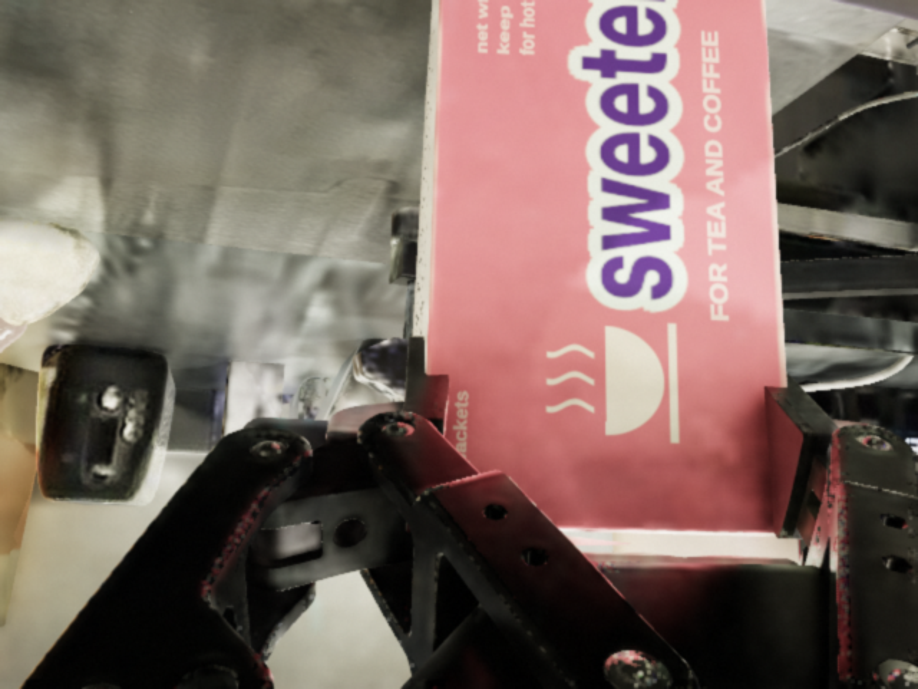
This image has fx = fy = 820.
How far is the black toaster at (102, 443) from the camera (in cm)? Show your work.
Physical size ~ 18.6 cm
Endpoints: (98, 504), (109, 346)
Size in pixels = sqrt((109 - 98)**2 + (504 - 346)**2) = 158 px
Distance from the camera = focal length * physical size / size in pixels = 820 * 18.6 / 158 = 96.5 cm
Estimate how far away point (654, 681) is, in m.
0.074
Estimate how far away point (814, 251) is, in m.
1.041
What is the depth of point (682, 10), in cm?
16.6
